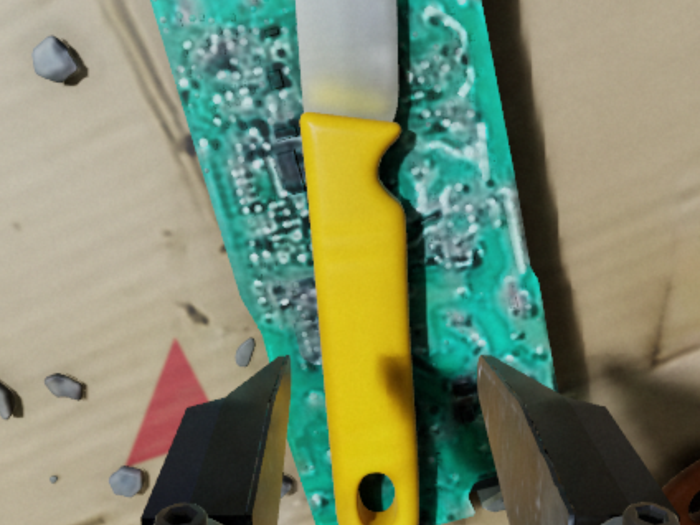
**So how far away from us is the point at (413, 218) in this picture?**
About 0.19 metres

**How much distance separates the camera from the small grey chunk at (58, 56)?**
About 0.20 metres

**Find the distance between the yellow handled knife at (352, 73) and the point at (189, 393).**
About 0.11 metres

**Distance from camera: which is greater, the point at (45, 329) or the yellow handled knife at (352, 73)?**
The point at (45, 329)

**0.11 metres — is the point at (68, 271) closer than that to the camera? (yes/no)**
No

